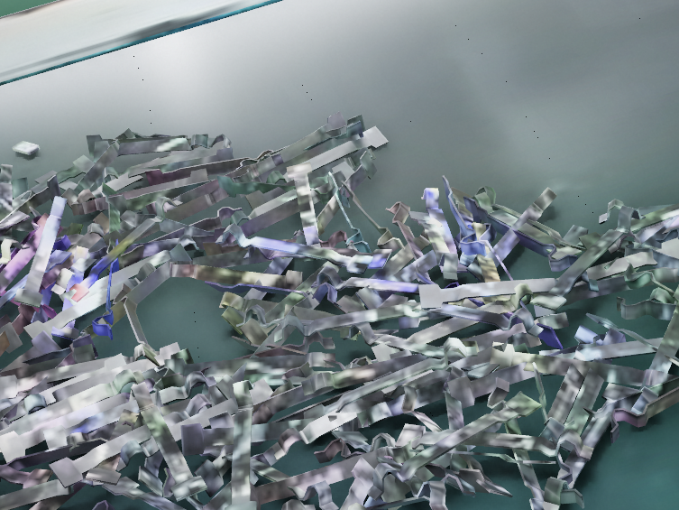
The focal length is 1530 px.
Camera distance of the surface at <2, 74>?
43.7 cm
Camera distance of the surface at <598, 68>?
36.0 cm
Camera distance of the surface at <497, 134>?
34.5 cm
